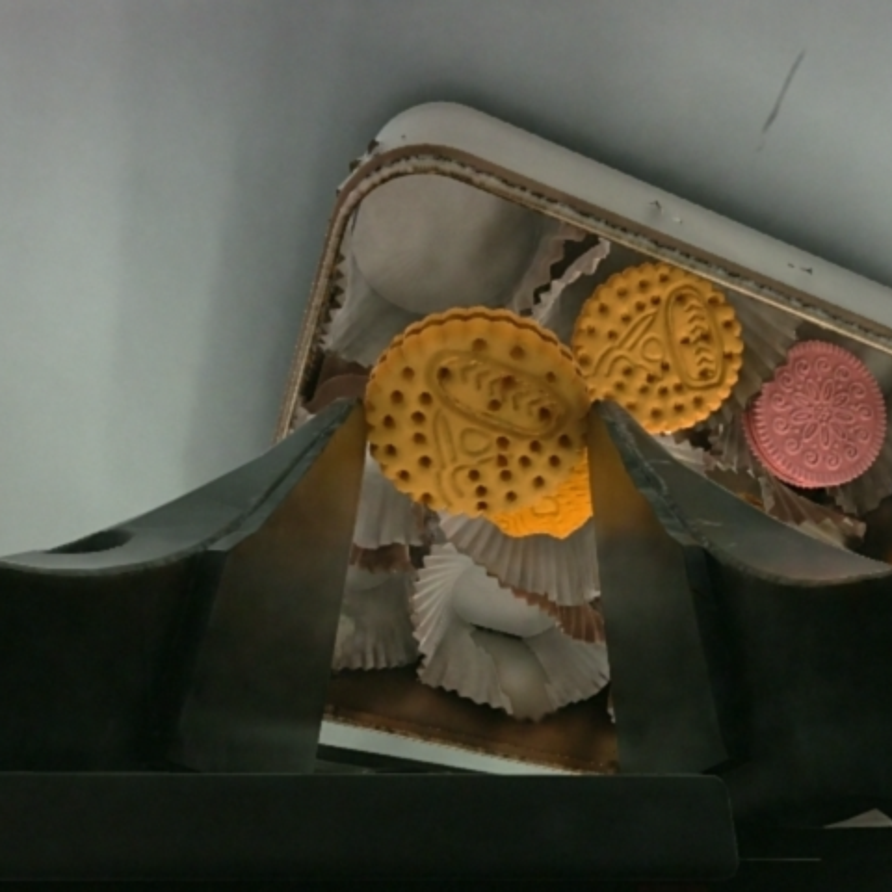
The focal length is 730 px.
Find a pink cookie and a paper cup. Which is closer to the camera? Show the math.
Pink cookie: at (794, 428), depth: about 21.6 cm
Paper cup: at (446, 630), depth: about 29.0 cm
Depths: 21.6 < 29.0
Closer to the camera: pink cookie
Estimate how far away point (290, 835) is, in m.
0.028
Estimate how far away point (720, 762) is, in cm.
7.0
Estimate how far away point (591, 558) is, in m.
0.262
